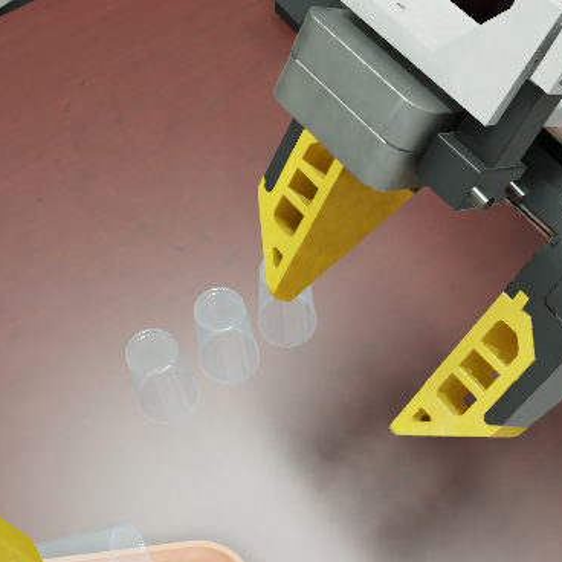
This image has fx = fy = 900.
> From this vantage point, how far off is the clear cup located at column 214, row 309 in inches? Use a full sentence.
The clear cup located at column 214, row 309 appears at a camera distance of 16.6 in.
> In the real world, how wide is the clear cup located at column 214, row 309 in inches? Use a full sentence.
A grasp on the clear cup located at column 214, row 309 requires a jaw opening of about 1.1 in.
